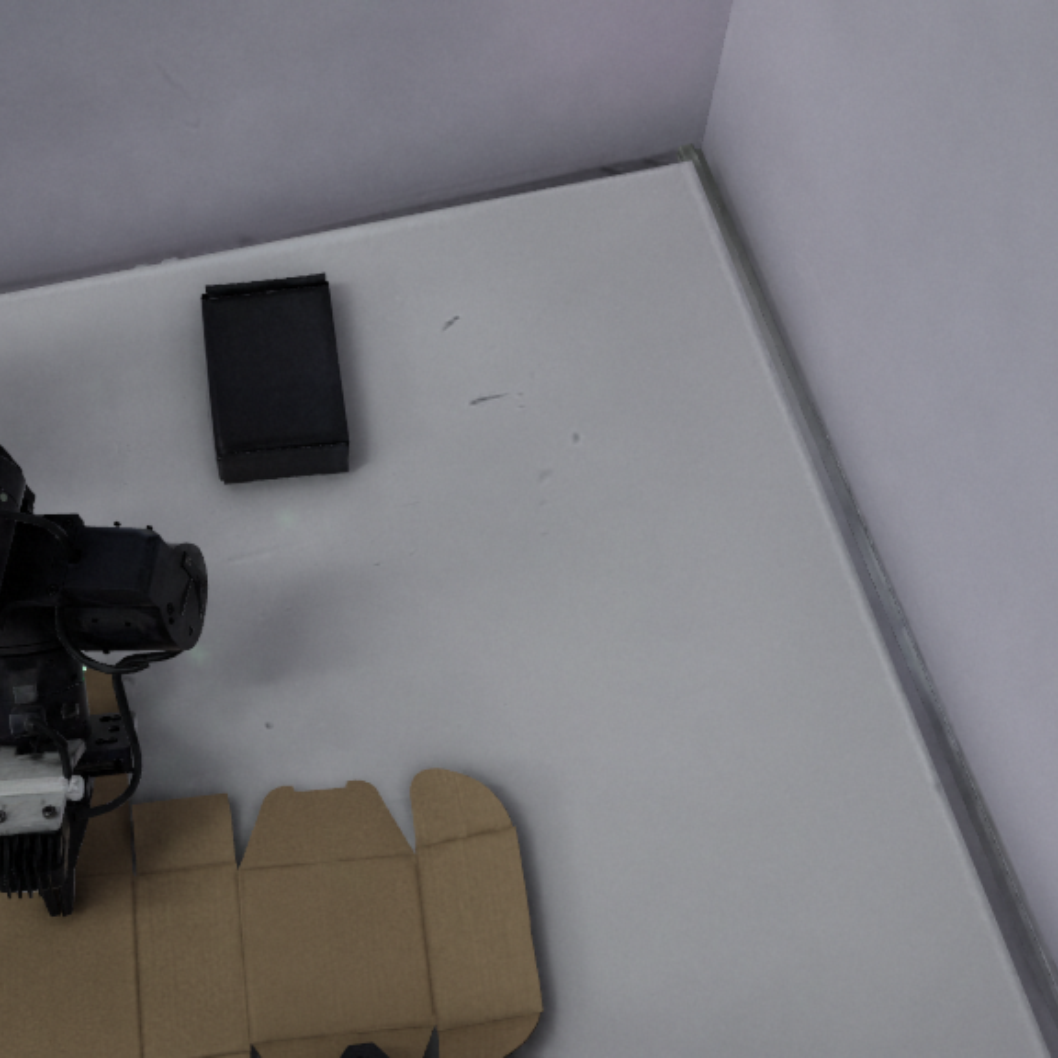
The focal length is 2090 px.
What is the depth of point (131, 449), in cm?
130.9
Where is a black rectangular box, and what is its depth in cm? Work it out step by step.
Position in the image: (259, 421)
Edge pixels: (205, 386), (339, 372)
Size in the image = √((339 − 205)² + (386 − 372)²) = 135 px
True size ≈ 8.4 cm
Depth = focal length × true size / size in the image = 2090 × 8.4 / 135 = 130.0 cm
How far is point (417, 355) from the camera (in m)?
1.348
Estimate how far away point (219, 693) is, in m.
1.230
